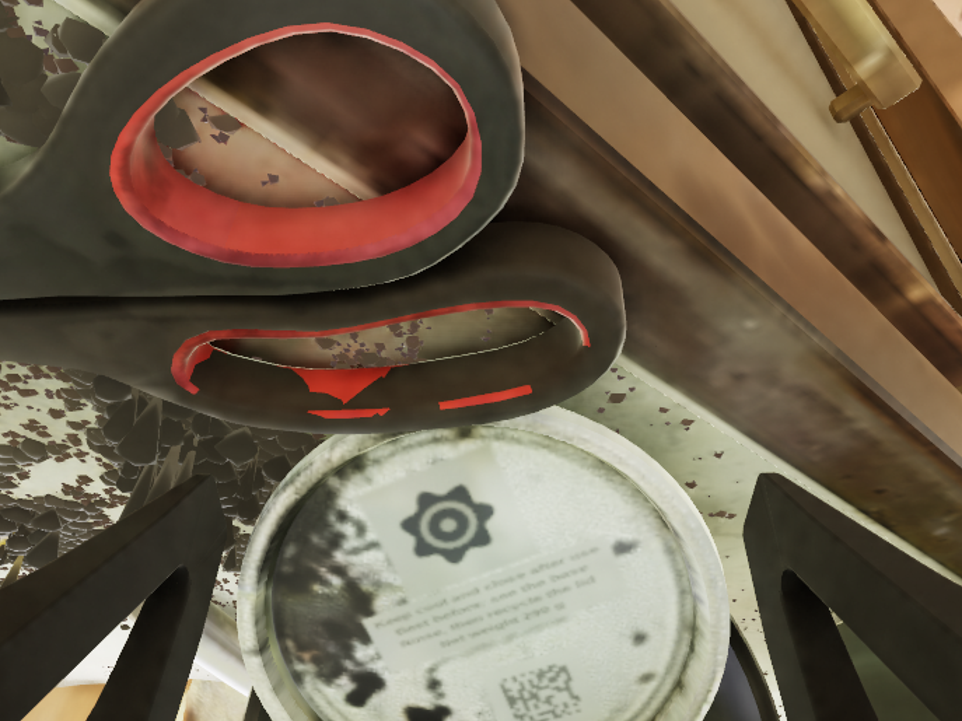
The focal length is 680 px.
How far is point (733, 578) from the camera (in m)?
0.192
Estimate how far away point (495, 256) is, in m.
0.084
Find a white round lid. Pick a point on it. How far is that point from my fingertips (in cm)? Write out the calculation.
Where the fingertips would meet: at (479, 500), depth ≈ 11.4 cm
White round lid: at (537, 592), depth ≈ 12.9 cm
Forward = object depth - fingertip depth = 12.9 - 11.4 = 1.5 cm
Right of the fingertips ≈ 1.2 cm
Down from the fingertips ≈ 2.1 cm
Total distance = √(forward² + right² + down²) = √(1.5² + 1.2² + 2.1²) = 2.8 cm
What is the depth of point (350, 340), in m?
0.113
